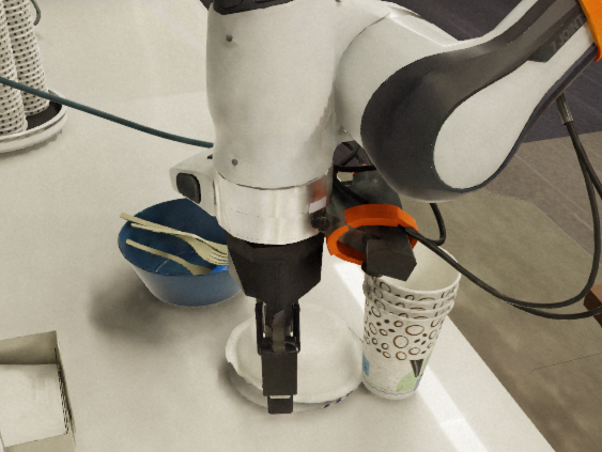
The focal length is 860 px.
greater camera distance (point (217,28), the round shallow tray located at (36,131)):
round shallow tray located at (36,131)
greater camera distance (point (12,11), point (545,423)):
point (545,423)
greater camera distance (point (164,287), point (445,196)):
point (164,287)
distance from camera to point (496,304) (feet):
8.0
